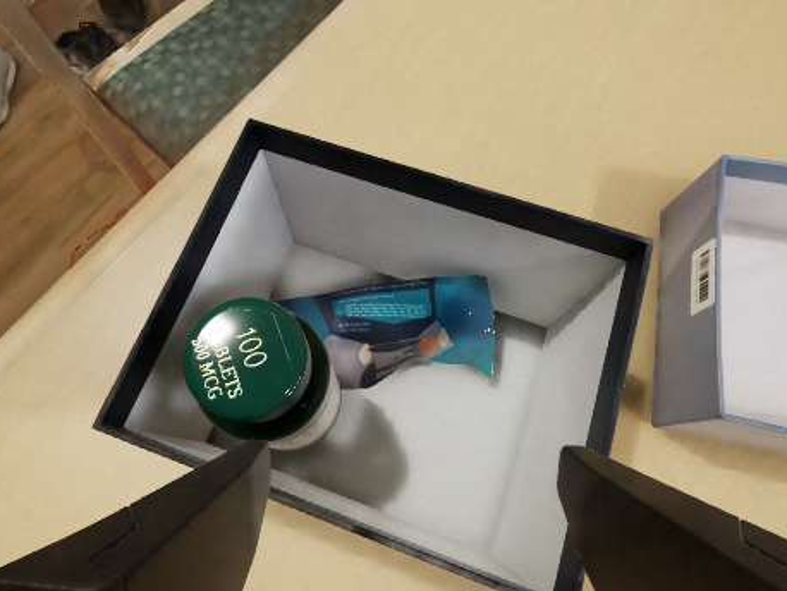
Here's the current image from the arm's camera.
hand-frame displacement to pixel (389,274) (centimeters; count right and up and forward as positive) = (-0.2, 1.0, 18.5)
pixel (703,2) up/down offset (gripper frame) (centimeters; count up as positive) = 17.4
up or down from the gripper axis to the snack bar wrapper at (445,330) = down
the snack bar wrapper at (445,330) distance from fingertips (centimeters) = 14.9
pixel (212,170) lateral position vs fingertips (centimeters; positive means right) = -10.7
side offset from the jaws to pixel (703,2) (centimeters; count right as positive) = 20.5
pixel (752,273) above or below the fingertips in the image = above
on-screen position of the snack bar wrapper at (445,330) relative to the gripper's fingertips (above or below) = above
